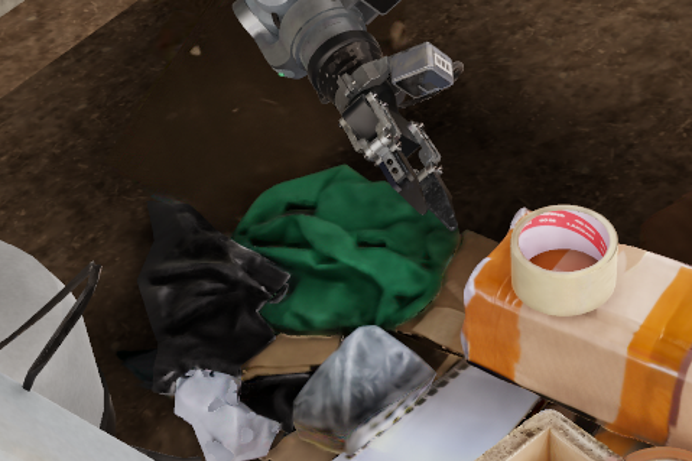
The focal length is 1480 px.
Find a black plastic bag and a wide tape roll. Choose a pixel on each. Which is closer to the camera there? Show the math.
Black plastic bag: at (224, 325), depth ≈ 178.6 cm
Wide tape roll: at (572, 301), depth ≈ 122.5 cm
Comparison: 122.5 < 178.6
Answer: wide tape roll
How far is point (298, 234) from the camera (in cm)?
185.8
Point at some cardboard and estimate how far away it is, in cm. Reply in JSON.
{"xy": [292, 457], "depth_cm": 164.7}
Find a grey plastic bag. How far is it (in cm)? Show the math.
Position in the image: (380, 385)
Opposite edges: (309, 442), (405, 346)
Size in the image = √((405 − 309)² + (442 − 346)²) = 136 px
Actual size ≈ 15.6 cm
Depth = focal length × actual size ÷ size in the image = 1480 × 15.6 ÷ 136 = 169.8 cm
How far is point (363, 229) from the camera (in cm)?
185.7
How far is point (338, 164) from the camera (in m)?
2.040
